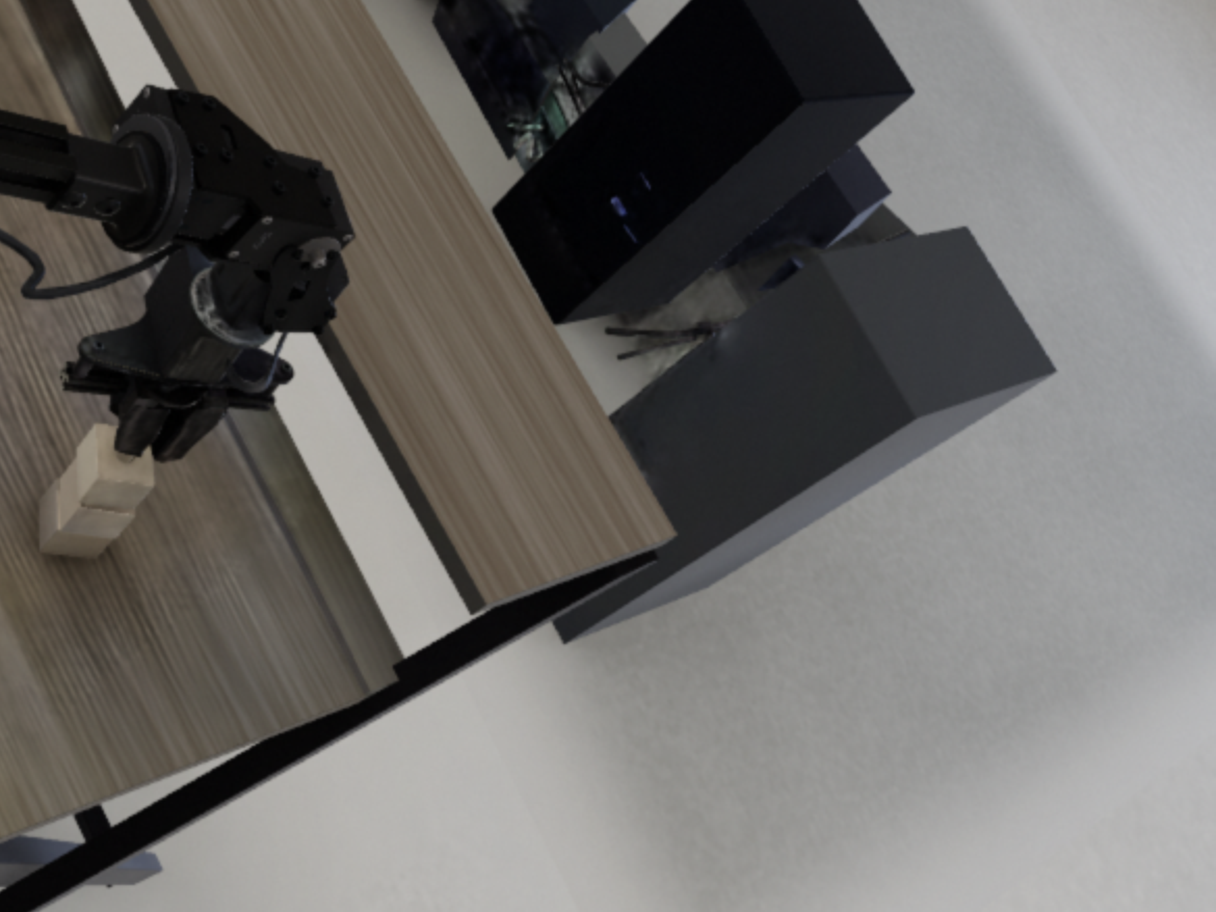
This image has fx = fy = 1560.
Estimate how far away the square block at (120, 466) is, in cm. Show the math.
Actual size ≈ 3.8 cm
Opposite edges: (76, 466), (153, 466)
Size in pixels = 153 − 76 = 77 px
Depth = focal length × actual size / size in pixels = 1560 × 3.8 / 77 = 77.0 cm
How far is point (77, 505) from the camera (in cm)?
76.3
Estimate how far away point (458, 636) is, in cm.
86.9
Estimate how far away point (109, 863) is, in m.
0.923
